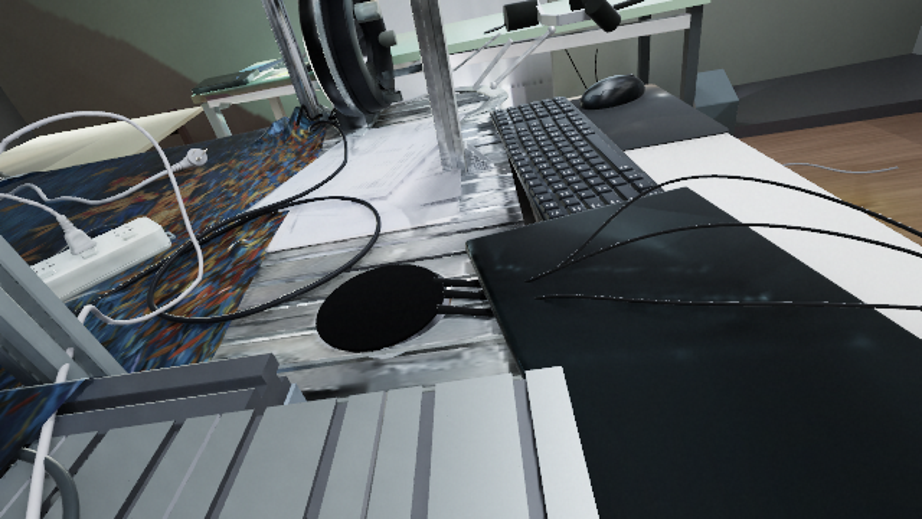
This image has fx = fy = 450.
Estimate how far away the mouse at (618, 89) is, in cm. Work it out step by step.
Actual span ≈ 10.4 cm
Edge pixels: (580, 99), (643, 84)
Span in pixels = √((643 − 580)² + (99 − 84)²) = 65 px
Depth = focal length × actual span / span in pixels = 450 × 10.4 / 65 = 72.0 cm
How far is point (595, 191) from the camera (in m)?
0.47
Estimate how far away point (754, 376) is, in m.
0.25
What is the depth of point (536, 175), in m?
0.53
